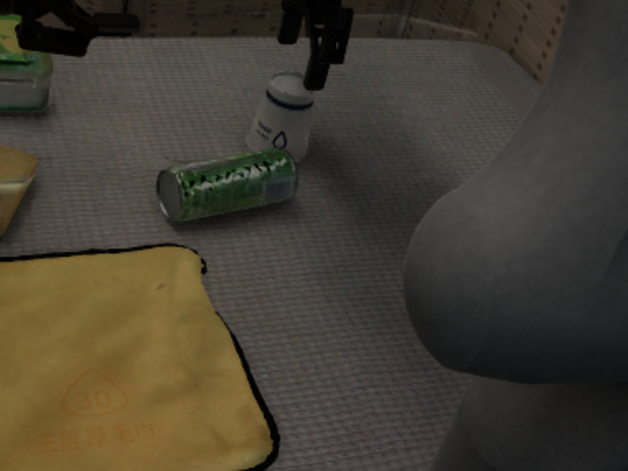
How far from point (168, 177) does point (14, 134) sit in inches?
7.71

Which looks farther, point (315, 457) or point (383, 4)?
point (383, 4)

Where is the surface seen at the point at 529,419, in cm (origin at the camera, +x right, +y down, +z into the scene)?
(12.7, 10.9, 66.7)

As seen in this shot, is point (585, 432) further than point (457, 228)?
Yes

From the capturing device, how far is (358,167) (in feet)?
4.201

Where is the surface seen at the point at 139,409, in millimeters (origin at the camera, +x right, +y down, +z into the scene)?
(-145, 145, 926)

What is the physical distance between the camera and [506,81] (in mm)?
1515

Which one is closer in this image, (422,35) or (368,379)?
(368,379)

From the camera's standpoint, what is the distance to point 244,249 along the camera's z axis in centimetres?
112.3

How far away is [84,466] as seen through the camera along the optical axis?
868 mm

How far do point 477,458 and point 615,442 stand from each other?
82 mm

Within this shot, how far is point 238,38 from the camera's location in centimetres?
144.7

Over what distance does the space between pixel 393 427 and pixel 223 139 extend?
0.431m

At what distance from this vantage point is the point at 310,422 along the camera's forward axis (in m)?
0.964

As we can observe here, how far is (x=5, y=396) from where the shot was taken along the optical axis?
902 mm

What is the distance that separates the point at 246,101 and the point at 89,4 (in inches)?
16.50

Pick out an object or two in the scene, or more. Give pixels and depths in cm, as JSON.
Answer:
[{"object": "yellow sponge", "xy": [0, 185], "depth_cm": 107.2}, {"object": "green can", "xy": [195, 185], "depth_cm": 110.3}, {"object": "yellow towel", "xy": [103, 379], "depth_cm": 94.2}]

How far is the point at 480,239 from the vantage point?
1.827 feet
